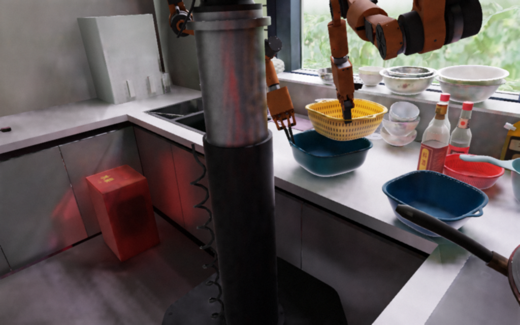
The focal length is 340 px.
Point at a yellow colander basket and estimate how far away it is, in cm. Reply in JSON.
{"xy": [364, 114], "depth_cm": 118.2}
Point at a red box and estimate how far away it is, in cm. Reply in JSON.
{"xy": [124, 228], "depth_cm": 178.5}
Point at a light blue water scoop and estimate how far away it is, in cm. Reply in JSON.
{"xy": [506, 164], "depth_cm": 94.8}
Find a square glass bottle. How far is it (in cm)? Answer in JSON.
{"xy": [436, 144], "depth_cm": 100.2}
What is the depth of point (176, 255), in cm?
186.9
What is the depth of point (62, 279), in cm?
174.3
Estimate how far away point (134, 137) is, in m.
2.041
